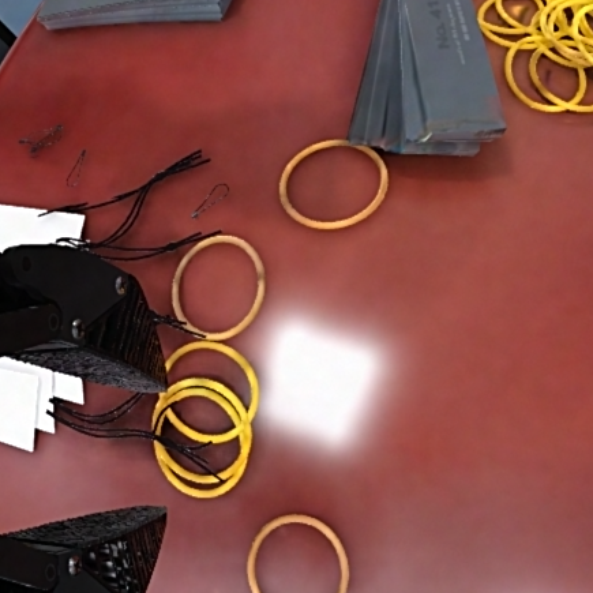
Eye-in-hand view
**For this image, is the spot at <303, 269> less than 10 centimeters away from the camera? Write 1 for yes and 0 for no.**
0

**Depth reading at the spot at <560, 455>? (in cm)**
20.9

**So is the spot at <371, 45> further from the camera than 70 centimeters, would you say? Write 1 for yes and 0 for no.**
0

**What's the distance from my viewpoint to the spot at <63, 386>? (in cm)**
26.0

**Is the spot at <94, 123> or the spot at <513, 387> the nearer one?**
spot at <513, 387>

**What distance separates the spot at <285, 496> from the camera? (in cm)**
22.8

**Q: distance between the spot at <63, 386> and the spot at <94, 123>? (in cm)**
14.6

